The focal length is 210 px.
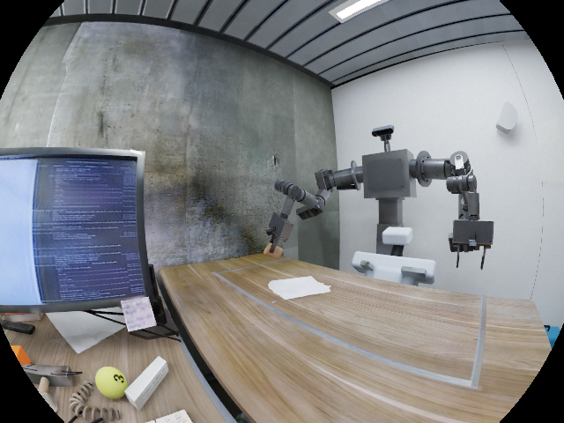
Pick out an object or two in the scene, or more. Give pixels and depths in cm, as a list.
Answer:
- white long block (147, 384): 24.1 cm
- yellow green ball (115, 374): 21.0 cm
- white paper (285, 287): 77.6 cm

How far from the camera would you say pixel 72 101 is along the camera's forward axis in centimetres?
60.1

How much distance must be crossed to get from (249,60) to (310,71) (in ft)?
2.097

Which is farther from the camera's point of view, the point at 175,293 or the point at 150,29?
the point at 150,29

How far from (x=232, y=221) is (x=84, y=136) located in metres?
1.030

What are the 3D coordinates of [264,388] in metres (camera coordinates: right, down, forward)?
(-0.030, 0.313, 0.276)

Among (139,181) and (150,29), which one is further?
(150,29)

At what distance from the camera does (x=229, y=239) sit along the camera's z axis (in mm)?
1252

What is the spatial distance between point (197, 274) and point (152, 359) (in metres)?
0.581

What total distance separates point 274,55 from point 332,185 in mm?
1193

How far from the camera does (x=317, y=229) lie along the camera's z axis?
1.758 meters

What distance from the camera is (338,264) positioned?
1.962 m

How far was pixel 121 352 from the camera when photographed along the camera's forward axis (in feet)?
1.108

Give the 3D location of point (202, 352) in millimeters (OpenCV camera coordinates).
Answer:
(-177, 314, 367)

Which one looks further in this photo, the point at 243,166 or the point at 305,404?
the point at 243,166

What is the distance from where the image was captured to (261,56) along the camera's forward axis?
137.2 centimetres

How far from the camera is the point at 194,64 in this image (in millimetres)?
1048

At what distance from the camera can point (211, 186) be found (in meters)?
1.181
